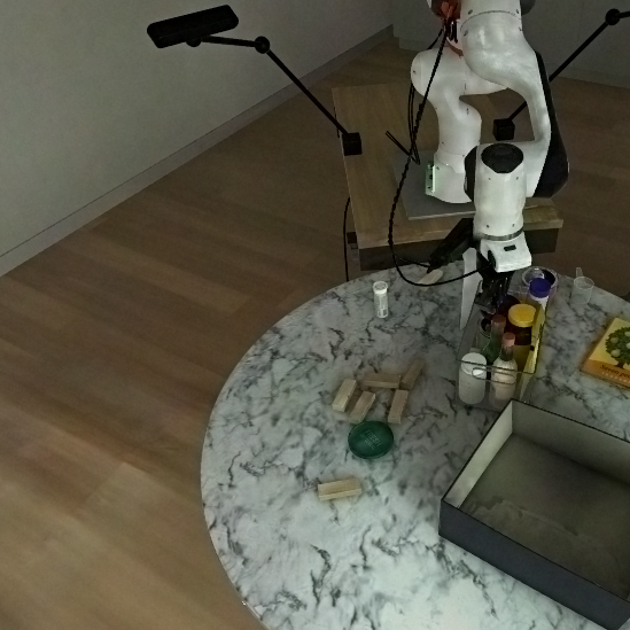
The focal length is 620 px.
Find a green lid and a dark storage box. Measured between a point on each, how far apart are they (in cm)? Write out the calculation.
Green lid: pixel (375, 440), depth ≈ 118.3 cm
Dark storage box: pixel (538, 497), depth ≈ 108.8 cm
Gap in the image plane ≈ 30.5 cm
Depth gap = 118.3 - 108.8 = 9.5 cm
Distance = √(gap in the image plane² + depth gap²) = √(30.5² + 9.5²) = 31.9 cm
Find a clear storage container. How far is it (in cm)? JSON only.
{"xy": [485, 395], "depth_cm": 120.5}
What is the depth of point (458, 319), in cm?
142.6
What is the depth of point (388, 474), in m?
1.133
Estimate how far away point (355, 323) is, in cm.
142.8
